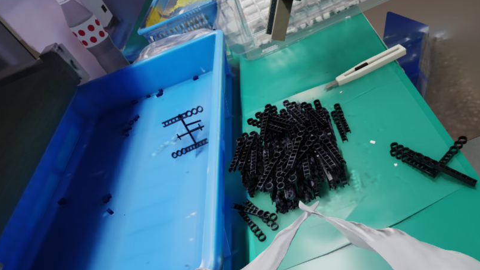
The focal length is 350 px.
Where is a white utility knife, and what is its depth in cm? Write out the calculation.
Position in the image: (398, 50)
Opposite edges: (324, 87), (405, 47)
Size in the image = sqrt((405 - 324)**2 + (87 - 47)**2) = 90 px
Real size ~ 14.2 cm
Depth = focal length * real size / size in the image = 350 * 14.2 / 90 = 55.2 cm
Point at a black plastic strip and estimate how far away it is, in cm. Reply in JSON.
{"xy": [179, 118], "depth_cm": 57.3}
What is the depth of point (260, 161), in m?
0.460
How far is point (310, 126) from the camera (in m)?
0.444
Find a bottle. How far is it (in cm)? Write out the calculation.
Position in the image: (90, 37)
Opposite edges: (81, 43), (103, 27)
Size in the image = sqrt((103 - 81)**2 + (43 - 27)**2) = 27 px
Real size ~ 6.2 cm
Depth = focal length * real size / size in the image = 350 * 6.2 / 27 = 80.4 cm
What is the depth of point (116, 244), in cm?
48.5
